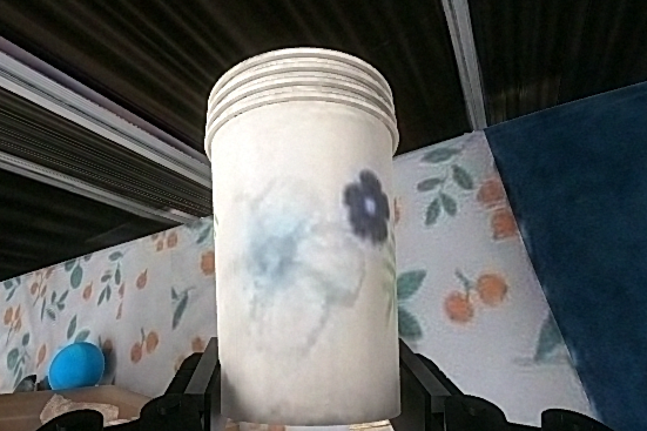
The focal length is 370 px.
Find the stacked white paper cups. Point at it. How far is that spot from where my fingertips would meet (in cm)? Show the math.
Where the fingertips would meet: pixel (306, 371), depth ≈ 12.2 cm
Stacked white paper cups: pixel (304, 268), depth ≈ 9.5 cm
Forward = object depth - fingertip depth = 9.5 - 12.2 = -2.7 cm
Right of the fingertips ≈ -0.2 cm
Down from the fingertips ≈ -4.0 cm
Straight-line distance = √(forward² + right² + down²) = √((-2.7)² + (-0.2)² + (-4.0)²) = 4.8 cm
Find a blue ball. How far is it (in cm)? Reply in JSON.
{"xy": [76, 363], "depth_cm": 44.9}
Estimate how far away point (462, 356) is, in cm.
28.8
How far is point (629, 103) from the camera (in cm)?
28.6
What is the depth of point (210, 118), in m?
0.130
